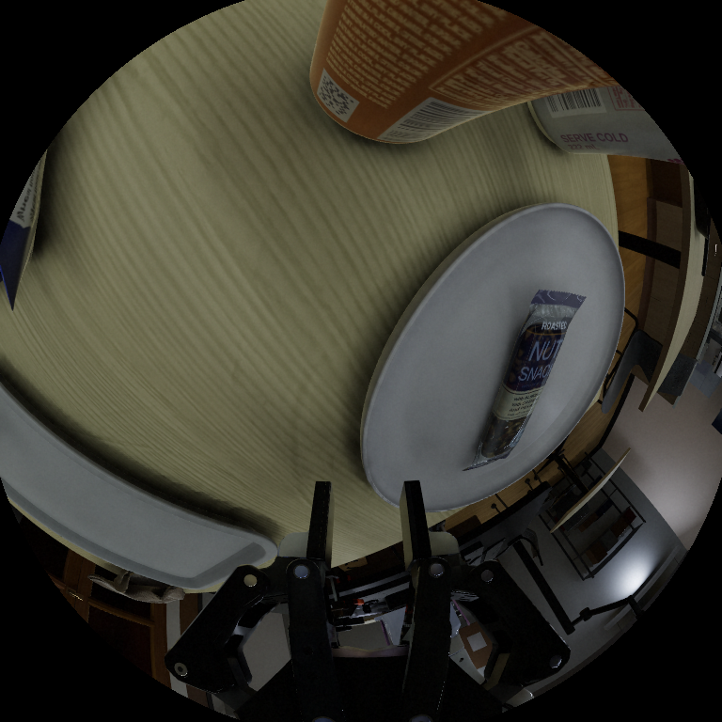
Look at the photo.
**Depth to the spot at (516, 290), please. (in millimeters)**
123 mm

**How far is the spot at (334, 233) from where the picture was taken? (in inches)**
3.6 in

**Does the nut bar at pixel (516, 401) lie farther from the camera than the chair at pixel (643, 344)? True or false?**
false

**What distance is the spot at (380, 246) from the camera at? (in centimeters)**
10.0 cm

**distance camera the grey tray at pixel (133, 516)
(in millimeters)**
140 mm

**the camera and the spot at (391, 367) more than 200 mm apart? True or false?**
false

